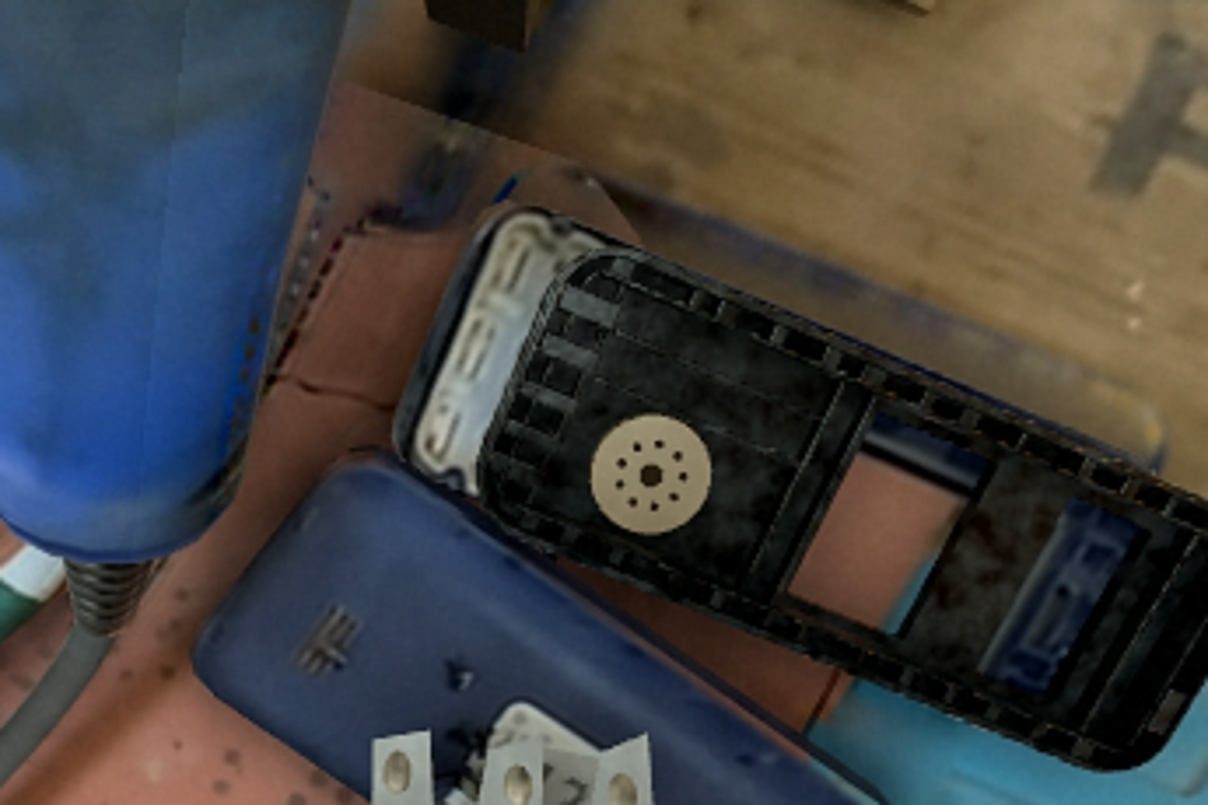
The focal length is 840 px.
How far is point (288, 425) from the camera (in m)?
0.13
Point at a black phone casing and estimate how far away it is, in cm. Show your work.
Position in the image: (649, 428)
Edges: (808, 657), (930, 378)
Apparent size = sqrt((930 - 808)**2 + (657 - 378)**2) = 305 px
Physical size ~ 4.2 cm
Distance from the camera = focal length * physical size / apparent size = 840 * 4.2 / 305 = 11.6 cm
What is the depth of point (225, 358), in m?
0.07
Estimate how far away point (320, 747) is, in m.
0.14
